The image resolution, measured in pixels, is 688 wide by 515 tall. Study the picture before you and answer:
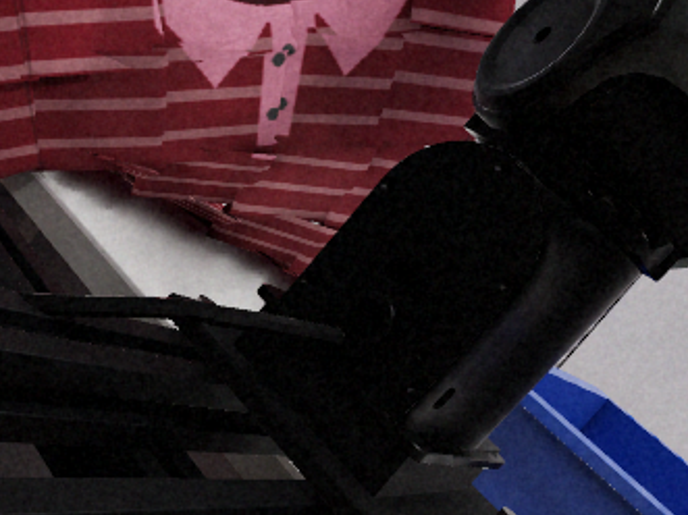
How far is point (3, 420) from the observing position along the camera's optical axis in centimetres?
21.1

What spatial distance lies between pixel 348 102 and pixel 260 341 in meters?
0.293

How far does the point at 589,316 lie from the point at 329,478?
0.334 ft

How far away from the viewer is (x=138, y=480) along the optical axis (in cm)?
18.8

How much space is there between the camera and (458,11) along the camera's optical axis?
53.8 cm

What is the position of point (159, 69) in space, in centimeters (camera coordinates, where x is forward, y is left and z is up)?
(47.8, 10.8, 10.9)

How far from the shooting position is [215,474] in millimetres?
1120

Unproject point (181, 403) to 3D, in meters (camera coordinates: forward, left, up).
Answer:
(0.264, 0.052, -0.047)

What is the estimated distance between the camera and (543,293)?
25.7cm

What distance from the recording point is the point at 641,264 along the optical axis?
288 millimetres

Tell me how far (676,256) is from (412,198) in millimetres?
97

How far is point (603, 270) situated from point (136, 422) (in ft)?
0.504

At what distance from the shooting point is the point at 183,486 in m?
0.200

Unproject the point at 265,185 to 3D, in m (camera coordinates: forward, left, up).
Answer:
(0.575, 0.055, 0.049)

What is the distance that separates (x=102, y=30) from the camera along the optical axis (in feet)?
1.519

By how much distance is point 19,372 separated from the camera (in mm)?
204
